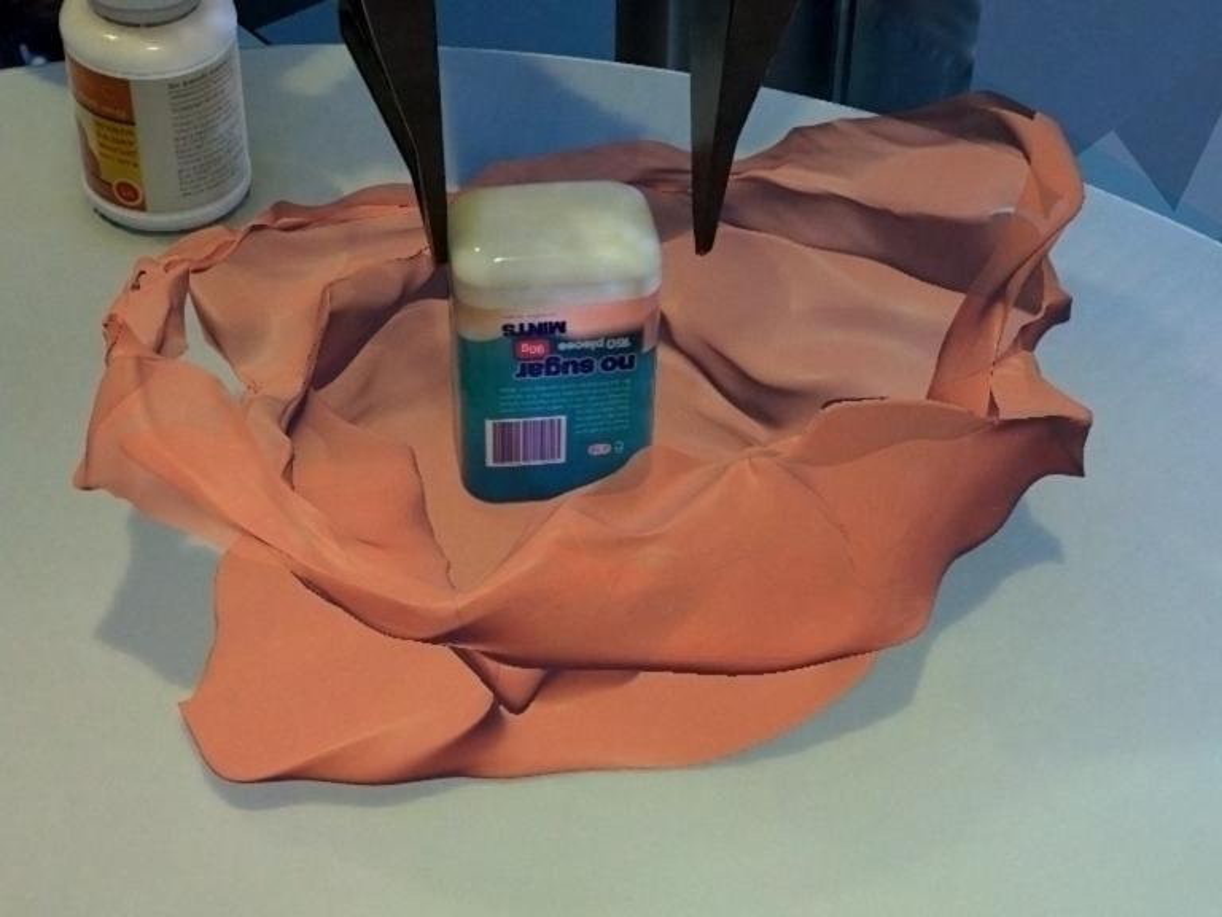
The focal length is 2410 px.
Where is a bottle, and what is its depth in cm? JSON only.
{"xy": [177, 159], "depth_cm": 79.4}
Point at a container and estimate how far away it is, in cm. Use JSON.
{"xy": [586, 330], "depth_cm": 68.6}
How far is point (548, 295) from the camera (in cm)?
67.4
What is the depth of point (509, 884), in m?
0.636
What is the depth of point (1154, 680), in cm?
70.8
